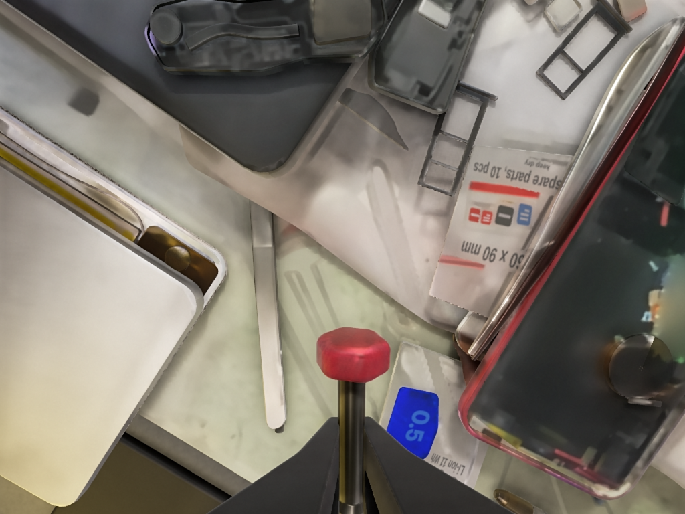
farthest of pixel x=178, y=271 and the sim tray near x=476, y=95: pixel x=178, y=271
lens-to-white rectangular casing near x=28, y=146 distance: 14.0cm
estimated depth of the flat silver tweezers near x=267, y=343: 15.2cm
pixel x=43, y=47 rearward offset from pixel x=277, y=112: 2.9cm
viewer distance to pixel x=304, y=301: 15.4cm
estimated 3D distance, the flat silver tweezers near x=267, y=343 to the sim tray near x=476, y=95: 12.8cm
